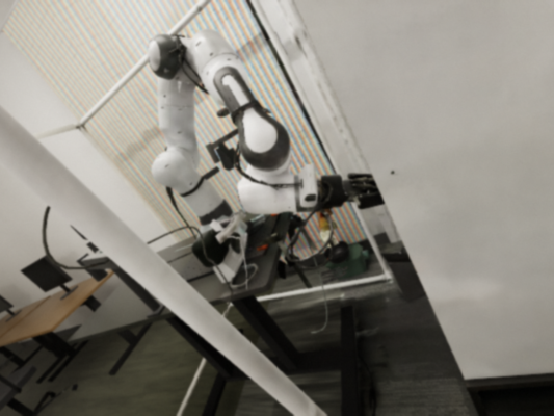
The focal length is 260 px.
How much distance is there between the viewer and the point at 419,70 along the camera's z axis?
1.198 feet

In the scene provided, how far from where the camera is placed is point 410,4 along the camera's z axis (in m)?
0.333

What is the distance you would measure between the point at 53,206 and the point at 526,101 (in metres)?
0.569

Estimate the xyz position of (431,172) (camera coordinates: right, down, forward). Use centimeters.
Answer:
(25.3, -5.8, 42.9)

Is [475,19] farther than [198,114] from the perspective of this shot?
No

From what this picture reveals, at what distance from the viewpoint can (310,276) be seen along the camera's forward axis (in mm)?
2122

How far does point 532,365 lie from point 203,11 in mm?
1889

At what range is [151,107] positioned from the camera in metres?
1.739

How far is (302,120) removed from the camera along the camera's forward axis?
1.563m

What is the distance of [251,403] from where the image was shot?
4.812 feet

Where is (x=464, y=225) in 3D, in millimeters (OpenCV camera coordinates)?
(329, 31, 462)

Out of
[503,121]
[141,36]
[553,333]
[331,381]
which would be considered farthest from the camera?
[141,36]

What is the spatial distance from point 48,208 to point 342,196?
510 mm

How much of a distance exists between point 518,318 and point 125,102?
7.109 feet

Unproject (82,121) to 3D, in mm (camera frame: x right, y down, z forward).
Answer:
(-1246, -554, 1662)

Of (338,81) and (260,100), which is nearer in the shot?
(338,81)

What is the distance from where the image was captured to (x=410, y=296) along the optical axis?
1466 mm

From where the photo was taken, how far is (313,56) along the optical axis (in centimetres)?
145.5

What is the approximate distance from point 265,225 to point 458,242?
68.7cm

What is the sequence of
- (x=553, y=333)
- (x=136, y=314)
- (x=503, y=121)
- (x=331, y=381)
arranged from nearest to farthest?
(x=503, y=121) < (x=553, y=333) < (x=136, y=314) < (x=331, y=381)

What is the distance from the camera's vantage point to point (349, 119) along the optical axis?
414 millimetres

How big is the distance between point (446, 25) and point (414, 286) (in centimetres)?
139.6

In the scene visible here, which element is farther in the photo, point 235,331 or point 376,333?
point 376,333
